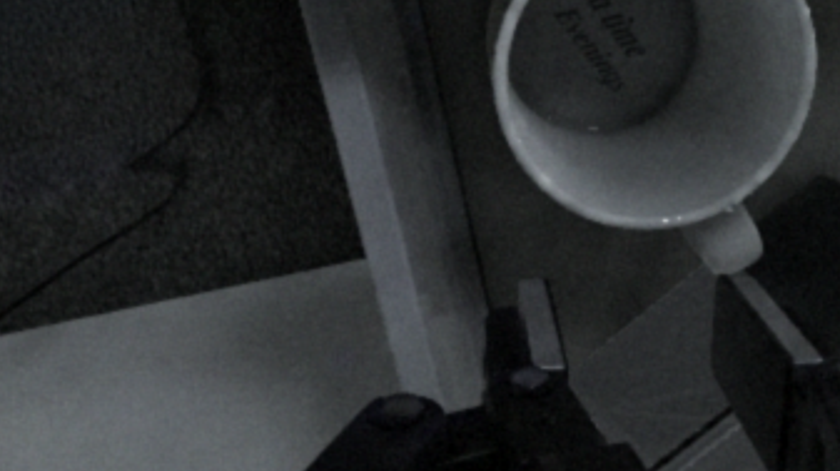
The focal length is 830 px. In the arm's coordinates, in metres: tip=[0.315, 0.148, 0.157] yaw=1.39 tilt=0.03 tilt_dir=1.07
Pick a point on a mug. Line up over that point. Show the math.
Mug: pixel (664, 53)
Spot straight below the gripper: (578, 212)
Error right in the image: about 0.047 m
Error up in the image: about 0.031 m
Image right, in the arm's axes = (cos(yaw), sin(yaw)) = (cos(1.39), sin(1.39)) = (0.180, 0.984)
Image up, in the arm's axes = (-sin(yaw), cos(yaw)) = (-0.984, 0.180)
Move = error right * image right + error up * image up = 0.047 * (0.180, 0.984) + 0.031 * (-0.984, 0.180) = (-0.022, 0.052) m
Target = tip + move = (0.315, 0.148) + (-0.022, 0.052) = (0.293, 0.200) m
Distance to move = sqrt((-0.022)^2 + 0.052^2) = 0.056 m
Lined up before the move (within 0.02 m)? 0.056 >= 0.02, so no
